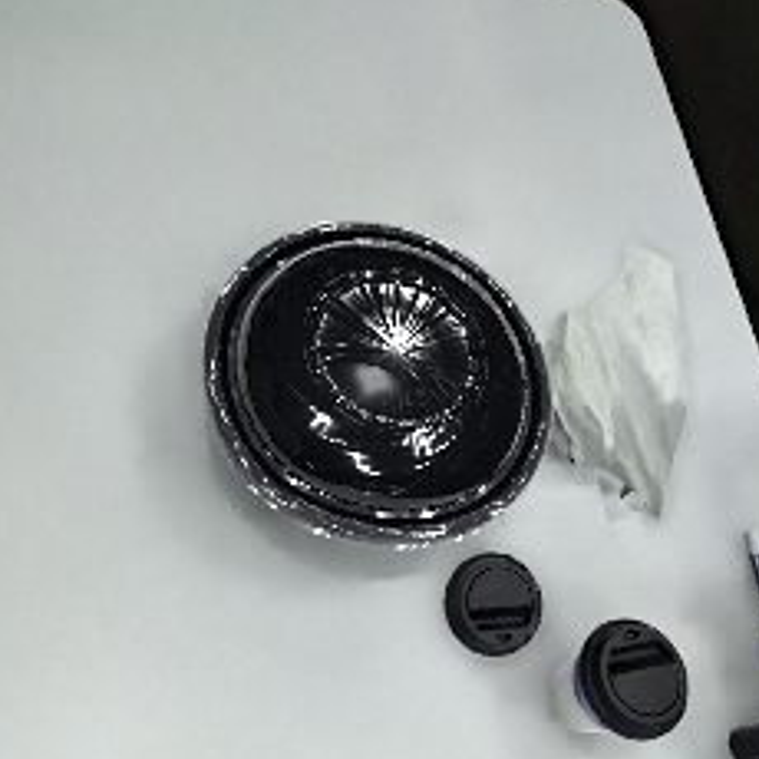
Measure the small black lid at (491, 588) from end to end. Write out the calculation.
Physical size ≈ 7.9 cm
Opposite edges: (491, 551), (491, 655)
Apparent size = 655 - 551 = 104 px
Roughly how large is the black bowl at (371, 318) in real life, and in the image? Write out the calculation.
Physical size ≈ 26.6 cm
Opposite edges: (198, 382), (551, 382)
Apparent size = 551 - 198 = 353 px
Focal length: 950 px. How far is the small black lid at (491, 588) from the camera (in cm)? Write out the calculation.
Distance from the camera = focal length * physical size / apparent size = 950 * 7.9 / 104 = 72.2 cm
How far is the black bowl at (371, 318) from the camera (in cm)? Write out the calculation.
Distance from the camera = focal length * physical size / apparent size = 950 * 26.6 / 353 = 71.6 cm
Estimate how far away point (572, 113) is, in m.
1.008
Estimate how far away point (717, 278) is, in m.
0.971
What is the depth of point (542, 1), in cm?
107.1
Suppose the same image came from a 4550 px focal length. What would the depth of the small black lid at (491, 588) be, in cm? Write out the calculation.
Distance from the camera = focal length * physical size / apparent size = 4550 * 7.9 / 104 = 345.6 cm
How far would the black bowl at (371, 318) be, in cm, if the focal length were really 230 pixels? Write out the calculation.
Distance from the camera = focal length * physical size / apparent size = 230 * 26.6 / 353 = 17.3 cm
